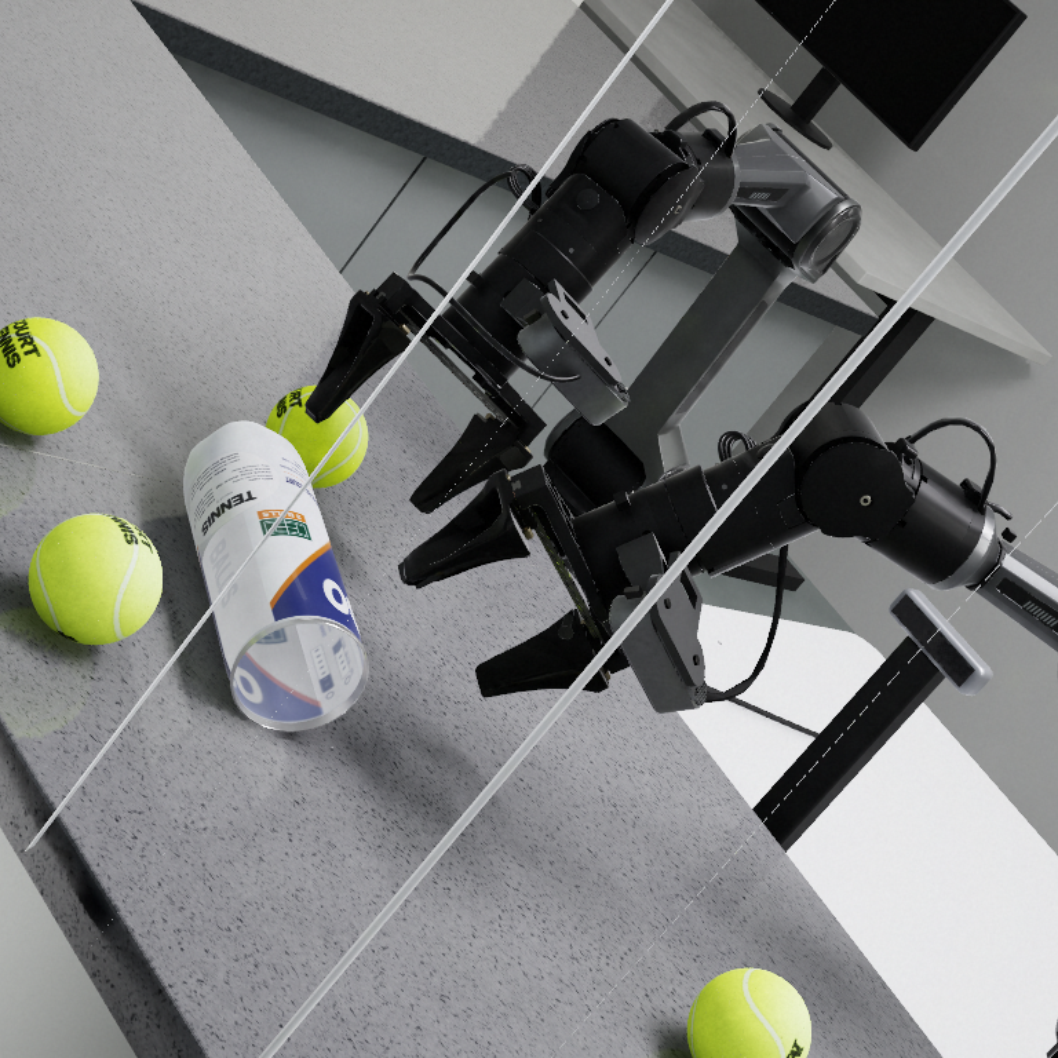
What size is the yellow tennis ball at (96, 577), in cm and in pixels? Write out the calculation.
Actual size ≈ 6.7 cm
Opposite edges: (48, 626), (142, 531)
Apparent size = √((142 − 48)² + (626 − 531)²) = 134 px
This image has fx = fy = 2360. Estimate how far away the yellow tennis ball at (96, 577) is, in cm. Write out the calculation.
Distance = focal length × actual size ÷ apparent size = 2360 × 6.7 ÷ 134 = 118.0 cm
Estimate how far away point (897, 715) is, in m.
1.679
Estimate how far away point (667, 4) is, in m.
0.925
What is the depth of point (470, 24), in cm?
304.6
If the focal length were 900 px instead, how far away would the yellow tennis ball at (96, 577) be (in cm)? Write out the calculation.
Distance = focal length × actual size ÷ apparent size = 900 × 6.7 ÷ 134 = 45.0 cm
